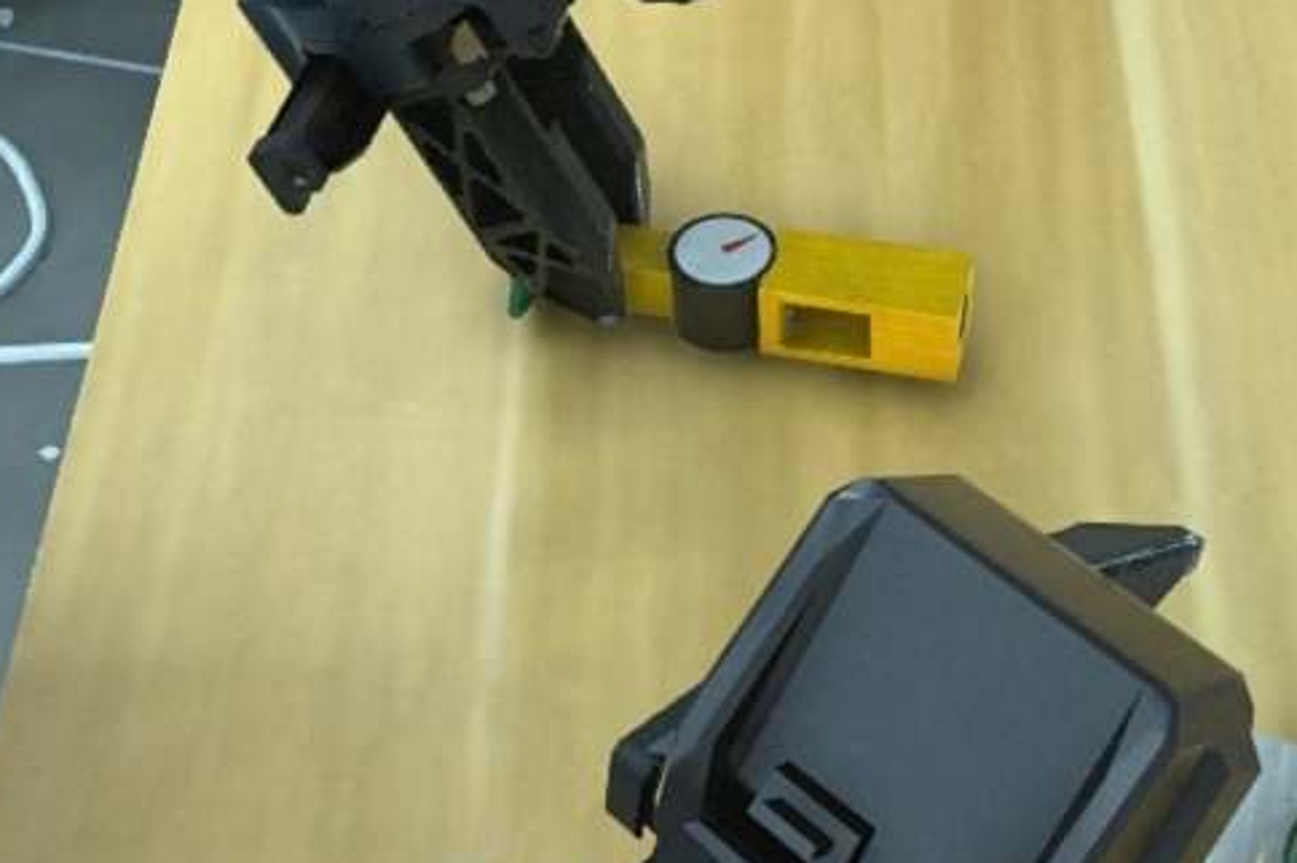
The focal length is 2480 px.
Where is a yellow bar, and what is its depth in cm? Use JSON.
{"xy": [888, 312], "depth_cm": 51.1}
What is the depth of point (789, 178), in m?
0.574
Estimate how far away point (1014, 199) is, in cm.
57.0
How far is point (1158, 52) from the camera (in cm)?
60.9
